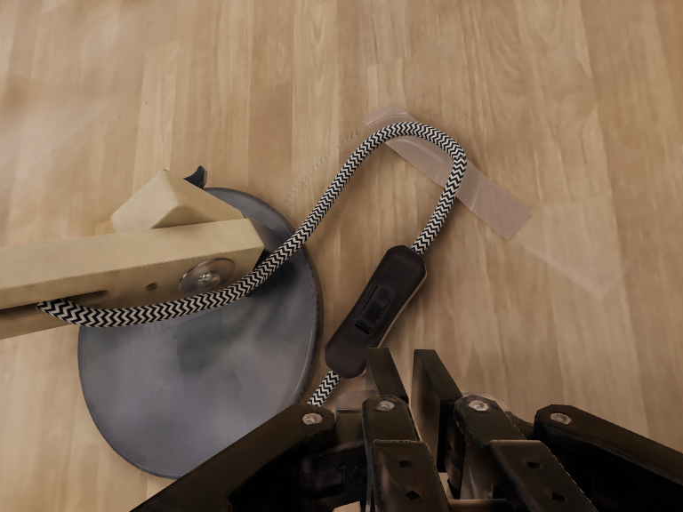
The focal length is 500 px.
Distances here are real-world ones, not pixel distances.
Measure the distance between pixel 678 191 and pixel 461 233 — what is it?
0.084m

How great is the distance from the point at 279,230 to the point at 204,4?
0.172 meters

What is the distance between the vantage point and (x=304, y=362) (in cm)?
22.9

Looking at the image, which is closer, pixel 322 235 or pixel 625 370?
pixel 625 370

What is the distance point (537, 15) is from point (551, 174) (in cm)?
7.9

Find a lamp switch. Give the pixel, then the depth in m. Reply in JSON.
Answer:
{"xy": [352, 336], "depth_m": 0.213}

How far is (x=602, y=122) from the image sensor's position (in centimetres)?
21.3

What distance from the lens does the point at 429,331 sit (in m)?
0.220

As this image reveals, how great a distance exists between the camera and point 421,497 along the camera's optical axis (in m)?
0.085

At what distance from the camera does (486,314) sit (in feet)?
0.697

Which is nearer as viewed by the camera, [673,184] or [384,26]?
[673,184]

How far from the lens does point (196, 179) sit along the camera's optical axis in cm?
20.2

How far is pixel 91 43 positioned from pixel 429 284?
0.298m

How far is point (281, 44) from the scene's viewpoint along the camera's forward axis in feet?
0.945

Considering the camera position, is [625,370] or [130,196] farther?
[130,196]

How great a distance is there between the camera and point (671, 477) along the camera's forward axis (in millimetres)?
99

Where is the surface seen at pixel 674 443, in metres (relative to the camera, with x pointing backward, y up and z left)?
(-0.179, -0.066, -0.118)

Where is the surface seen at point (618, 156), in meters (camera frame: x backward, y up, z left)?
(-0.208, 0.041, -0.114)
